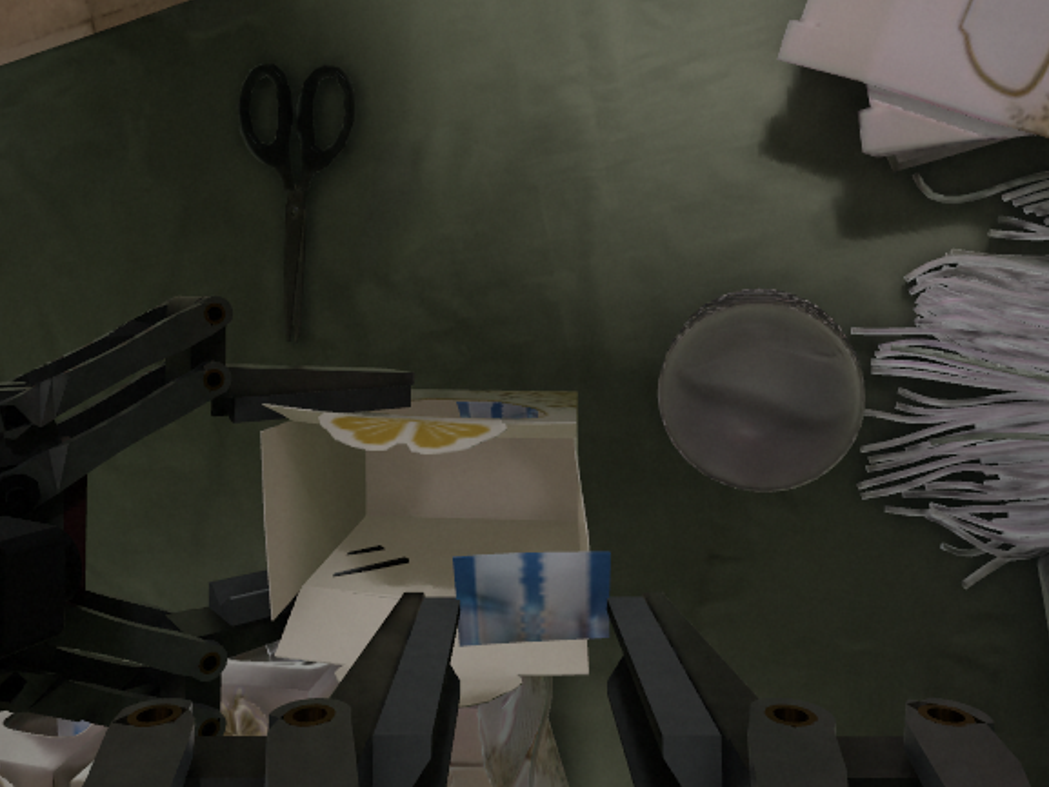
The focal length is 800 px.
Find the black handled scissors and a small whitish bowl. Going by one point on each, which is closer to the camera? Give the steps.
Black handled scissors: at (277, 160), depth ~ 45.0 cm
Small whitish bowl: at (715, 386), depth ~ 36.7 cm
Depths: 36.7 < 45.0
Closer to the camera: small whitish bowl
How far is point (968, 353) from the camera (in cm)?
35.7
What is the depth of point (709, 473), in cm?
34.3
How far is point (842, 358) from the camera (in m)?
0.33
